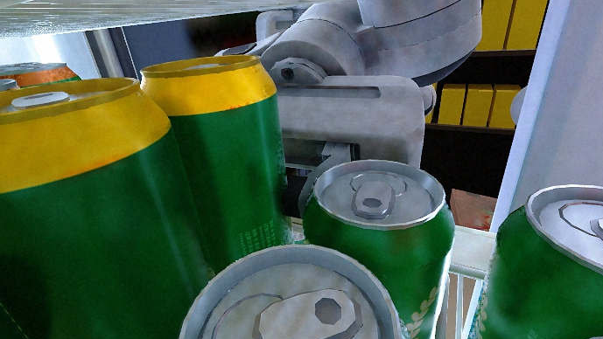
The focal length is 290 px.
[request] Point (285,100) or point (23,243): which one is nearer the camera?
[reply] Point (23,243)
[request] When you look at this picture and think about how far things are from the camera, which would you say is nearer, point (23,78) or point (17,102)?
[reply] Point (17,102)
[request] Compared with point (601,275), is point (340,159) farther from the camera?
[reply] Yes
